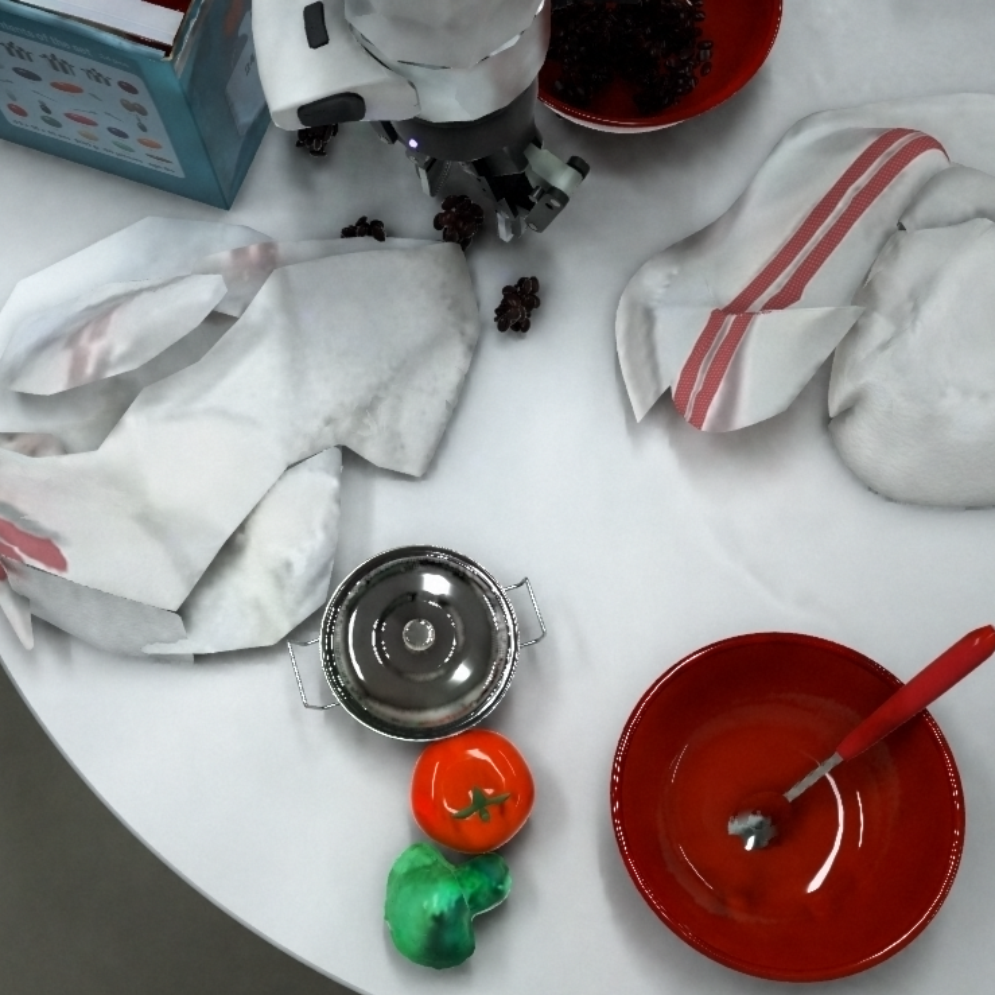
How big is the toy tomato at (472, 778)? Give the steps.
Actual span ≈ 5.9 cm
Opposite edges: (472, 729), (472, 853)
Apparent span = 853 − 729 = 124 px
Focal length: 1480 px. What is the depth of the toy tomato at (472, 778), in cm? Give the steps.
Distance from the camera = focal length × actual span ÷ apparent span = 1480 × 5.9 ÷ 124 = 70.4 cm
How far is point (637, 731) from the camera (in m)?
0.71
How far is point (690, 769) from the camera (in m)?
0.74
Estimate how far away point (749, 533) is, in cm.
78.2
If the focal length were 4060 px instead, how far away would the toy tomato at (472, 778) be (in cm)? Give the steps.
Distance from the camera = focal length × actual span ÷ apparent span = 4060 × 5.9 ÷ 124 = 193.2 cm
